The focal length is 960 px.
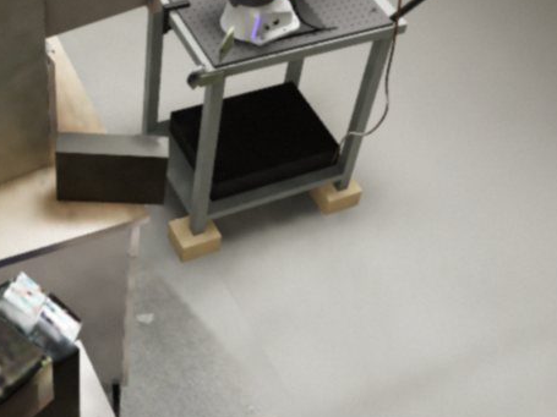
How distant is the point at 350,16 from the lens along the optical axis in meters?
2.79

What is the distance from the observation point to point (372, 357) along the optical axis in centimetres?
305.3

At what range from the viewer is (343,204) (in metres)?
3.41

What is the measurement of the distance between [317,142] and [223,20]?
742mm

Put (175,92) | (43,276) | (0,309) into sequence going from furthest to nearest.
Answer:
1. (175,92)
2. (43,276)
3. (0,309)

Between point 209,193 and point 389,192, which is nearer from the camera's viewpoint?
point 209,193

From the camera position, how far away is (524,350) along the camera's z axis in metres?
3.16

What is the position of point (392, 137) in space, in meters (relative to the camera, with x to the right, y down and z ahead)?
(0.439, -0.274, 3.714)

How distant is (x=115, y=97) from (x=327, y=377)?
1.38 metres

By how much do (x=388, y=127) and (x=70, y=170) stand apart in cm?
191.6

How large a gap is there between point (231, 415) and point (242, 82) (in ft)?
4.79

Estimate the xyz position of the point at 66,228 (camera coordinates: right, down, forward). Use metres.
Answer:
(-0.466, 0.043, 2.090)

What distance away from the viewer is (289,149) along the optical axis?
3222 mm

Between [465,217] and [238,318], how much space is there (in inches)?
38.35

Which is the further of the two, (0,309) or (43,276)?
(43,276)

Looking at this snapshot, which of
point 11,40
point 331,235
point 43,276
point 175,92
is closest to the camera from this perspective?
point 11,40

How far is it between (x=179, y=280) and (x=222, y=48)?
91.2 cm

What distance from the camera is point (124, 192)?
6.985 ft

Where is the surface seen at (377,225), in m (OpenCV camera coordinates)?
(0.351, 0.061, 3.413)

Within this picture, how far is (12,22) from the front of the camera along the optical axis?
182.8cm

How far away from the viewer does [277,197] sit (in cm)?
322.0

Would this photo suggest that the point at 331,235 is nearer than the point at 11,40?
No

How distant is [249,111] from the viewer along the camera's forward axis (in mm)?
3313
